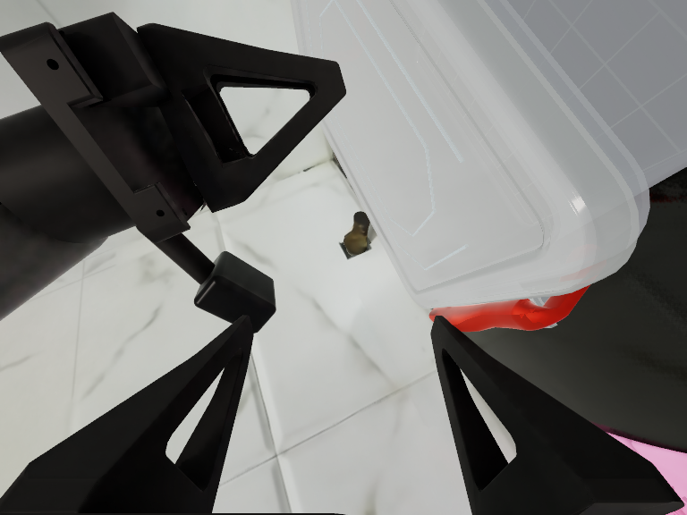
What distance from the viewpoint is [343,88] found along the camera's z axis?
12.9 centimetres

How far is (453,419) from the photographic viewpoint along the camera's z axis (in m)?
0.106

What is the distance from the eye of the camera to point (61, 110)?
7.5cm

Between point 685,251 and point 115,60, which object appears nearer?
point 115,60

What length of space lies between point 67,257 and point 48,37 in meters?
0.093

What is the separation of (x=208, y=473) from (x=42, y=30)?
14.4cm

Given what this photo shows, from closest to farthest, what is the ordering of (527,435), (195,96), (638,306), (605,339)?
(527,435)
(195,96)
(638,306)
(605,339)

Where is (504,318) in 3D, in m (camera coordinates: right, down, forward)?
(0.050, 0.019, 0.082)

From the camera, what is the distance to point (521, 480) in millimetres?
68

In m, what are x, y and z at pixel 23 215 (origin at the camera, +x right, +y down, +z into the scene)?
(-0.123, -0.016, 0.100)

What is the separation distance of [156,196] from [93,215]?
0.152ft

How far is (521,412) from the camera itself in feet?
0.223

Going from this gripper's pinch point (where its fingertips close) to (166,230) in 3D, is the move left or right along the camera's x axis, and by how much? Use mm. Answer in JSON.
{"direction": "left", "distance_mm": 64}

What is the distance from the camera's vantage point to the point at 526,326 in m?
0.075

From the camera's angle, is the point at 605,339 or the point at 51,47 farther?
the point at 605,339

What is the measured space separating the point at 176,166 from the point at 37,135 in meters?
0.049

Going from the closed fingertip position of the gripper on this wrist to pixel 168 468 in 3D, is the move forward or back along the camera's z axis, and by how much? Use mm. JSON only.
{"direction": "back", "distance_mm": 57}

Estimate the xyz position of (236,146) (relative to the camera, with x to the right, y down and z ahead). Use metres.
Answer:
(-0.049, -0.051, 0.118)

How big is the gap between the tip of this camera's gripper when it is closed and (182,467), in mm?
80

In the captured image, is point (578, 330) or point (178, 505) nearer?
point (178, 505)

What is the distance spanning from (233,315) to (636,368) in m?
0.238

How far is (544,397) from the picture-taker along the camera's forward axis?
0.073 metres

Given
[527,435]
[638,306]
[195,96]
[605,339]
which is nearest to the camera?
[527,435]

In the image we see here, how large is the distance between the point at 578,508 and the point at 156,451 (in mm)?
97

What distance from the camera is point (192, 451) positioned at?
9.7cm

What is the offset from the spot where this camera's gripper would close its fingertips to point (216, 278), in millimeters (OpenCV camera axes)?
(-67, -22, 11)

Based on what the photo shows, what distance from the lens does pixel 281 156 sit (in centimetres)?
12.4
